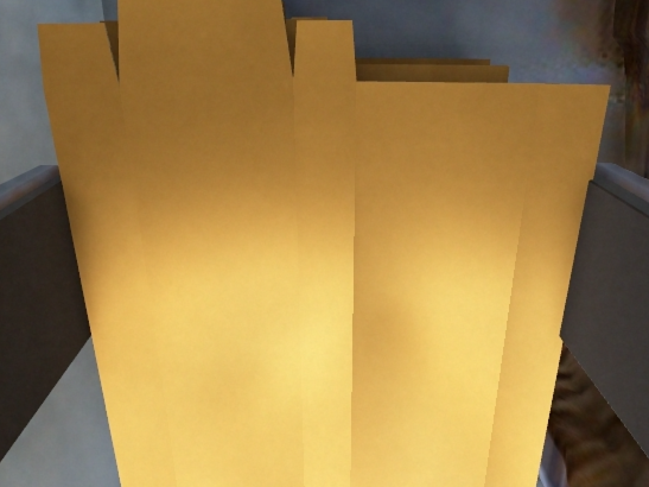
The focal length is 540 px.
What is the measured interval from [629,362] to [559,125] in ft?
0.116

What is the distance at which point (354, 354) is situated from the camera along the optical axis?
10.5 centimetres

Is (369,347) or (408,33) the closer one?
(369,347)

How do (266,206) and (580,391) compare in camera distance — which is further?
(580,391)

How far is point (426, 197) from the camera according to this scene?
91 millimetres

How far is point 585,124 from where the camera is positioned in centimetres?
8.1

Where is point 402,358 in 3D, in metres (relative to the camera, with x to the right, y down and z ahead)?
(0.015, 0.022, 0.104)

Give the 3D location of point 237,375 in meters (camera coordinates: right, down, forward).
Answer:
(-0.017, 0.026, 0.105)

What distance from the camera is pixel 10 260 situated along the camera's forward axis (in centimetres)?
7.0

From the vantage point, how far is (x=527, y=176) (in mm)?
86

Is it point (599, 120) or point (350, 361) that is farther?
point (350, 361)

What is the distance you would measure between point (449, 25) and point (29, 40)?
97 mm

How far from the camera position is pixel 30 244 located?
75mm

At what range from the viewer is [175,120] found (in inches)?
3.35

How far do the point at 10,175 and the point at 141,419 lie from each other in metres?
0.057

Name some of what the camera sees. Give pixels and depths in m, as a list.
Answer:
- cardboard blank (421, 352): 0.102 m

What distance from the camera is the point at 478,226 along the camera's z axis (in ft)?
0.299
